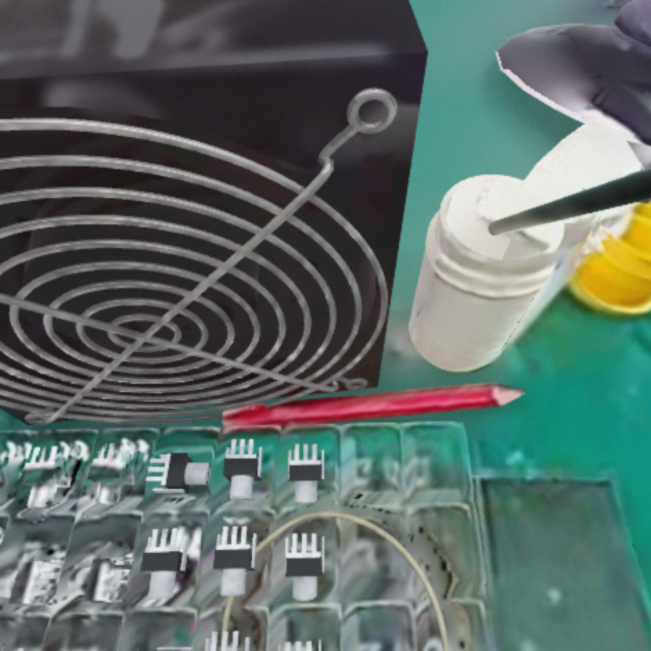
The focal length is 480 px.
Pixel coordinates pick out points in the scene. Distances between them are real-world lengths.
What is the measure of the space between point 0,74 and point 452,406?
14.1cm

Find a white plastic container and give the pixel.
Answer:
(477,316)

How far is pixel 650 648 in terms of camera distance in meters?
0.127

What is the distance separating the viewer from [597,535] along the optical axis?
0.465 ft

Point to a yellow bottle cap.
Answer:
[640,279]

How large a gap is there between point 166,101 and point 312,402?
0.108 m

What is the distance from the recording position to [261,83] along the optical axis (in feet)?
0.230

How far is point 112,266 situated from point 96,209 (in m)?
0.016

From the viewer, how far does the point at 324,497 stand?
0.147m

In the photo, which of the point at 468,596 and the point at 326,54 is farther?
the point at 468,596

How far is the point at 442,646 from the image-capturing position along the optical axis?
0.123m

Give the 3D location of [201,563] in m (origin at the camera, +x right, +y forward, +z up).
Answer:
(-0.034, 0.138, -0.066)

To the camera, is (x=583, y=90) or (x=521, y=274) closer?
(x=521, y=274)

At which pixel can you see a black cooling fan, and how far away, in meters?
[121,130], 0.068 meters

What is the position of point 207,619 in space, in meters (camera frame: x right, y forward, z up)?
(-0.031, 0.131, -0.078)

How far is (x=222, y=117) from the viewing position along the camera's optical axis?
0.244 feet

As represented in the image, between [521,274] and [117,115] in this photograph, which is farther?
[521,274]

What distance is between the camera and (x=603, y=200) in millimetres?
73

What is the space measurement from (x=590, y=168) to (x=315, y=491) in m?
0.177

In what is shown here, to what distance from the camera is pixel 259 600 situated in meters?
0.132
